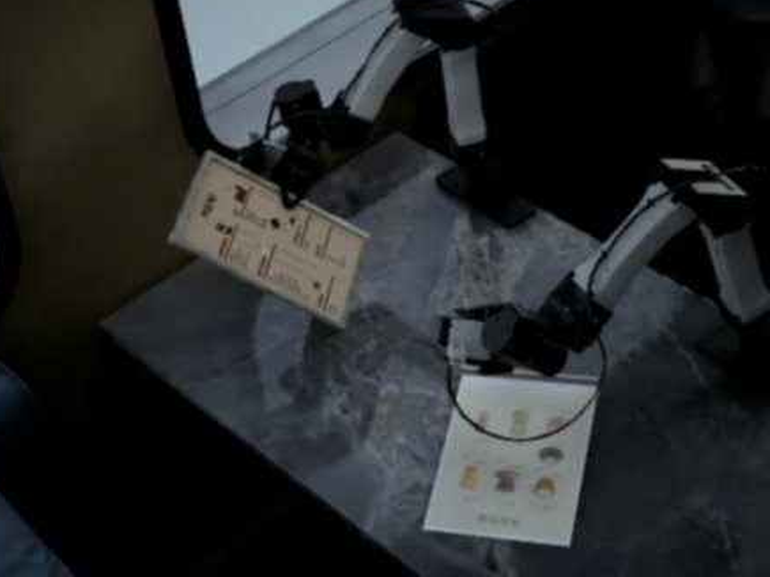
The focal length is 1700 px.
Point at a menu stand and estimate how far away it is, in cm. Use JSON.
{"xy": [243, 209], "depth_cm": 266.2}
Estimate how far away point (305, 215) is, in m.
2.720
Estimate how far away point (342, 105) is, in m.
2.792
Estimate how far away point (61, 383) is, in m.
2.891
